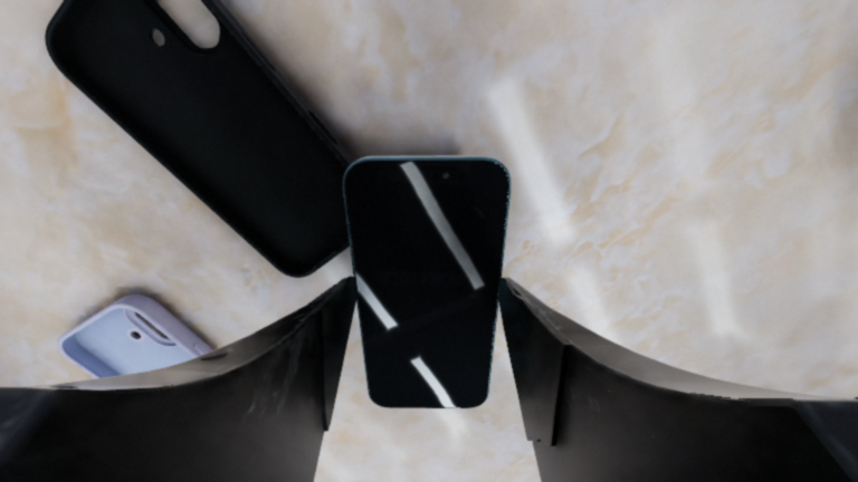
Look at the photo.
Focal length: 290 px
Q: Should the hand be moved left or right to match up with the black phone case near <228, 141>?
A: left
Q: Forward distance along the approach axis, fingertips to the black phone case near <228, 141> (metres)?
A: approx. 0.057 metres
